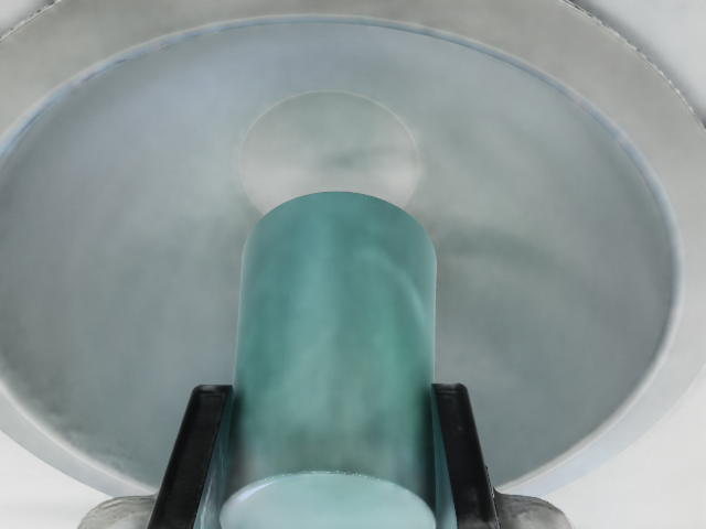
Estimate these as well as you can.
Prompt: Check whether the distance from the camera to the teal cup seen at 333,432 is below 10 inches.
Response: Yes

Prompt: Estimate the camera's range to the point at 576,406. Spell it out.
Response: Seven inches

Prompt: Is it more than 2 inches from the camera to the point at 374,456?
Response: Yes

